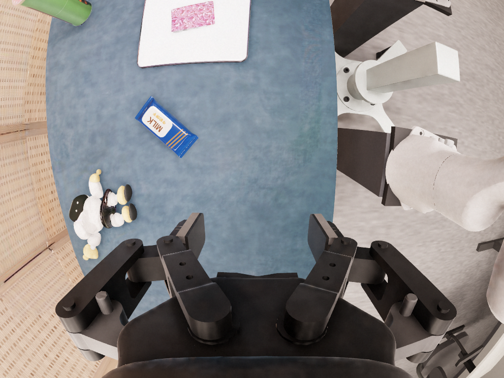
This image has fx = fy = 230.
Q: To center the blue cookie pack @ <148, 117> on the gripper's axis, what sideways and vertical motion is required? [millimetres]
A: To line the gripper up with the blue cookie pack @ <148, 117> in its own frame, it should move 202mm left and 90mm up.
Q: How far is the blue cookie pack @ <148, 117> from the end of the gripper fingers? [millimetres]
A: About 351mm.
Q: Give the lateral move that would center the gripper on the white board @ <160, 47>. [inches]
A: 7.5in left, more or less.
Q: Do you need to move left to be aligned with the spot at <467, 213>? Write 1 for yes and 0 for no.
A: 0
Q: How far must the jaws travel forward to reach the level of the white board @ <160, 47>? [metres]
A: 0.294m along the approach axis.
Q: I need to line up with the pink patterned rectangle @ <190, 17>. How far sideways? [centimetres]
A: Roughly 12.8cm left for the pink patterned rectangle @ <190, 17>.
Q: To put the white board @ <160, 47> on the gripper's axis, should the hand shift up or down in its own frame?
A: For pointing at the white board @ <160, 47>, the required vertical shift in the gripper's own frame is up.
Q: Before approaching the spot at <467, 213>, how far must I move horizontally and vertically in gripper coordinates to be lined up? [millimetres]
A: To line the gripper up with the spot at <467, 213> in its own frame, it should move 289mm right and 25mm down.
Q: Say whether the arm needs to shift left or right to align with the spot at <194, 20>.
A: left
